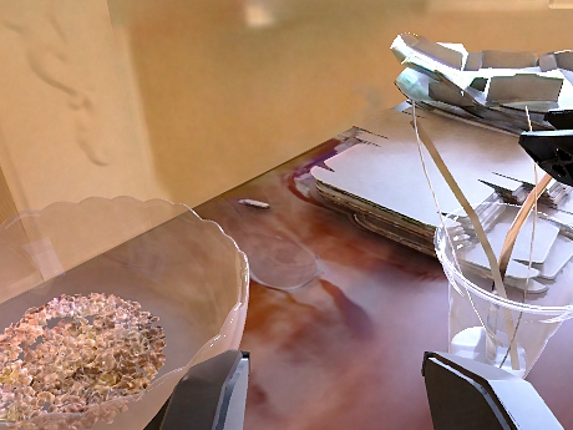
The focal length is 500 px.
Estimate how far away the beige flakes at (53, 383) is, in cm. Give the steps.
Real size ≈ 2.2 cm
Edges: (36, 376), (68, 390)
Apparent size = √((68 − 36)² + (390 − 376)²) = 35 px
Distance = focal length × real size / apparent size = 500 × 2.2 / 35 = 31.4 cm
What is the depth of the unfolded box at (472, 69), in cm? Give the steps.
Real size ≈ 22.0 cm
Edges: (397, 60), (569, 82)
Apparent size = √((569 − 397)² + (82 − 60)²) = 173 px
Distance = focal length × real size / apparent size = 500 × 22.0 / 173 = 63.6 cm
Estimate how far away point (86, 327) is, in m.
0.342
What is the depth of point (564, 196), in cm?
50.8
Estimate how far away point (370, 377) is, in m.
0.331
